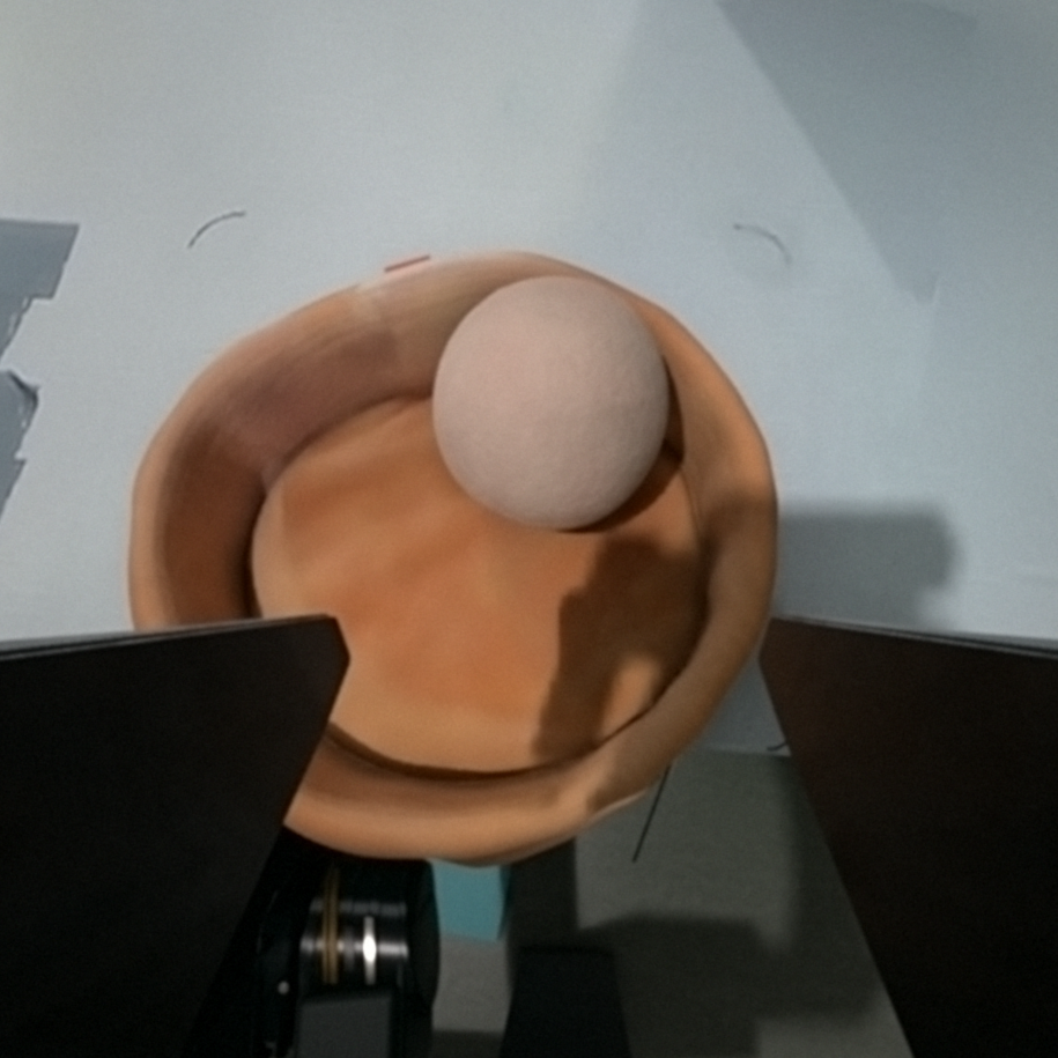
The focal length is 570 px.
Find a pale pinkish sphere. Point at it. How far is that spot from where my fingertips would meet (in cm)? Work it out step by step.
Where the fingertips would meet: pixel (553, 636), depth ≈ 10.2 cm
Pale pinkish sphere: pixel (590, 374), depth ≈ 17.0 cm
Forward = object depth - fingertip depth = 17.0 - 10.2 = 6.8 cm
Right of the fingertips ≈ 0.9 cm
Down from the fingertips ≈ -6.8 cm
Total distance = sqrt(forward^2 + right^2 + down^2) = sqrt(6.8^2 + 0.9^2 + (-6.8)^2) = 9.7 cm
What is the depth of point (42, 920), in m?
0.046
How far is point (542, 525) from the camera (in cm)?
20.6
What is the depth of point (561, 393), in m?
0.169
